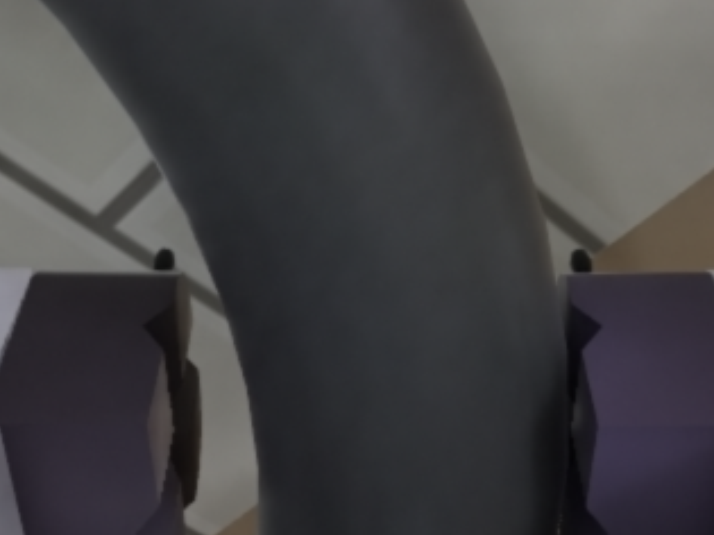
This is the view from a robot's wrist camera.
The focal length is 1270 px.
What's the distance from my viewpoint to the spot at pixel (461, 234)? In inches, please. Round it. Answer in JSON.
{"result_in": 3}
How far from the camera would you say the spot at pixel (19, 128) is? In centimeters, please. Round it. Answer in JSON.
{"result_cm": 14}
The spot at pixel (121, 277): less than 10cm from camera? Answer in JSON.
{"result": true}
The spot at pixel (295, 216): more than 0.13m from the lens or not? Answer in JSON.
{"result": false}
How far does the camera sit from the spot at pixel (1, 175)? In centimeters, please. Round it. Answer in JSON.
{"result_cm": 14}
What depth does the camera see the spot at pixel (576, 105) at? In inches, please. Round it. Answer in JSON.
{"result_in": 5}
